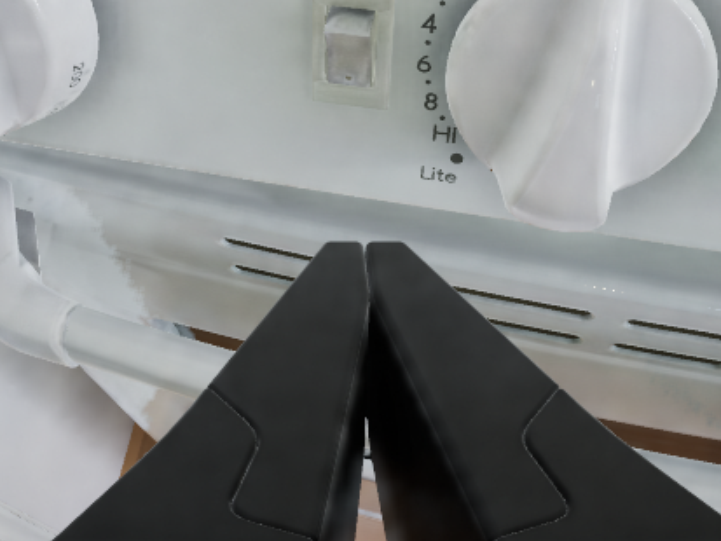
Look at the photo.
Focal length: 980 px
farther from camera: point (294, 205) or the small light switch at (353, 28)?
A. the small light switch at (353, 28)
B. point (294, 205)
B.
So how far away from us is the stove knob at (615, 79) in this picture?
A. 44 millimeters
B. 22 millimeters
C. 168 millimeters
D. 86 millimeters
C.
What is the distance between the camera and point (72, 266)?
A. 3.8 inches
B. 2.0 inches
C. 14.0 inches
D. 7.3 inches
C.
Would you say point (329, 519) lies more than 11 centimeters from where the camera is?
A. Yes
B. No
B.
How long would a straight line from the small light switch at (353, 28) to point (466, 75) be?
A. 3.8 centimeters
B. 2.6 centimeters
B.
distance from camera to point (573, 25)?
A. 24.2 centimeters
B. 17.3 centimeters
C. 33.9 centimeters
B.
